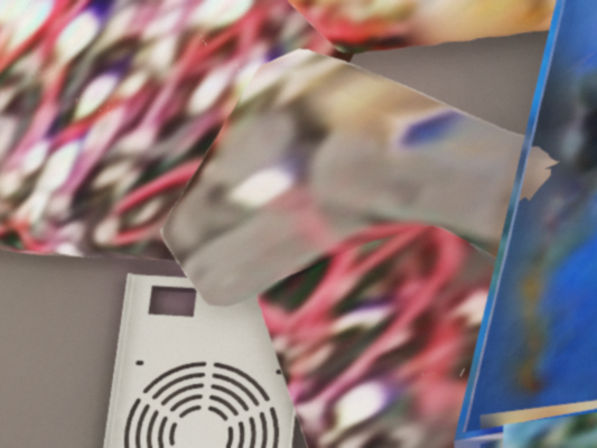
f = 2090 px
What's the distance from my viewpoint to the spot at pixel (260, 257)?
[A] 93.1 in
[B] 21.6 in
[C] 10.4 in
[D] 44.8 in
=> D
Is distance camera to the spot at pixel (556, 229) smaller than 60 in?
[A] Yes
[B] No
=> A
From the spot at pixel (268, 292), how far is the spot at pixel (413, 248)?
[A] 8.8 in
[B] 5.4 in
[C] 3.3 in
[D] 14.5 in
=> C
